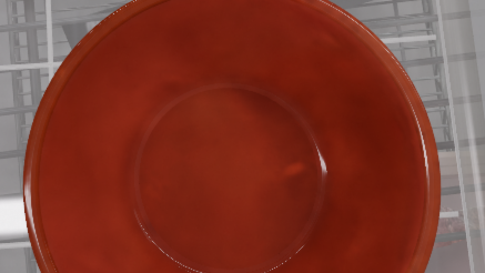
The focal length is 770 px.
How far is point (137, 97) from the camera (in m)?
0.340
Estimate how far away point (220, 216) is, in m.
0.341
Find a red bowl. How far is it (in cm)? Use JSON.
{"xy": [278, 185], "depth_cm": 34.3}
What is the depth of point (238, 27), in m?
0.330
